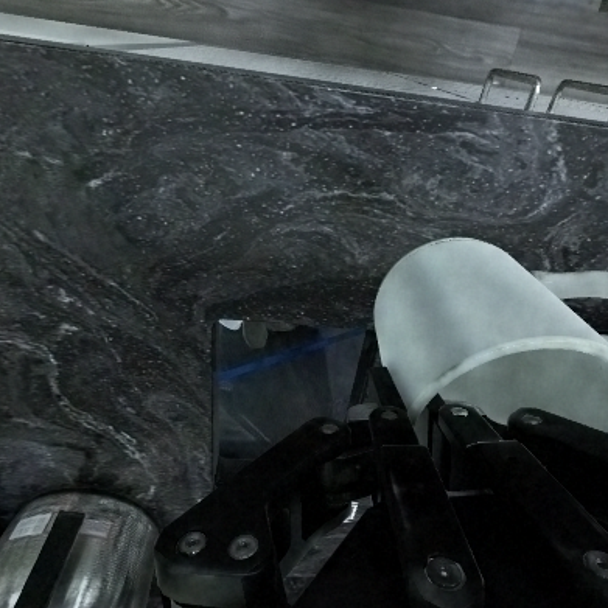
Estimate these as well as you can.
1. Estimate depth: the rounded silver appliance @ (75, 591).
(A) 15 inches
(B) 29 inches
(A)
2. What's the camera depth reading for the spot at pixel (11, 42)?
(A) 39 inches
(B) 5 inches
(C) 19 inches
(D) 10 inches
(D)
3. Depth estimate for the spot at pixel (181, 262), please.
(A) 13 inches
(B) 22 inches
(A)
4. what is distance of the spot at pixel (341, 325) to the camera
(A) 27 inches
(B) 106 inches
(C) 54 inches
(D) 14 inches
(D)
5. If you measured straight from the rounded silver appliance @ (75, 591) to the spot at pixel (6, 272) with a ruler, what would you get?
(A) 11 inches
(B) 37 inches
(C) 20 inches
(D) 67 inches
(A)
6. Find the distance between the spot at pixel (506, 512) and the camera.
(A) 2 inches
(B) 6 inches
(C) 3 inches
(D) 12 inches
(C)
7. Depth to the spot at pixel (6, 272), please.
(A) 6 inches
(B) 13 inches
(B)
8. does the spot at pixel (118, 434) sit closer to the lens than the spot at pixel (164, 283) does
(A) Yes
(B) No
(B)
